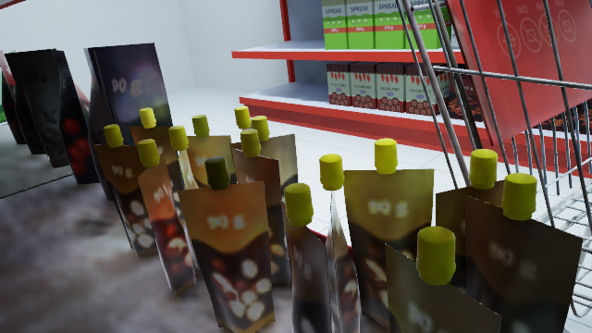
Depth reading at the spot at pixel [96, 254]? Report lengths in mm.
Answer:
About 508 mm.
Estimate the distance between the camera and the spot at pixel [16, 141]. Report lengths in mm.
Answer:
About 1059 mm.
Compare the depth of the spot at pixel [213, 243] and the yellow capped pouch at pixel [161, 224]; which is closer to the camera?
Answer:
The spot at pixel [213, 243].
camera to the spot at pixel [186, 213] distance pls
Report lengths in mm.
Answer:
About 322 mm.
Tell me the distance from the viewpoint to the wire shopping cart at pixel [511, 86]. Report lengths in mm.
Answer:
About 403 mm.
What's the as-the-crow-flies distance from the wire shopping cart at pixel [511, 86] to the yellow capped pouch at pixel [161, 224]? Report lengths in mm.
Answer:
About 371 mm.
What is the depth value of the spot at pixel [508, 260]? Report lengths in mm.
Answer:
About 241 mm.
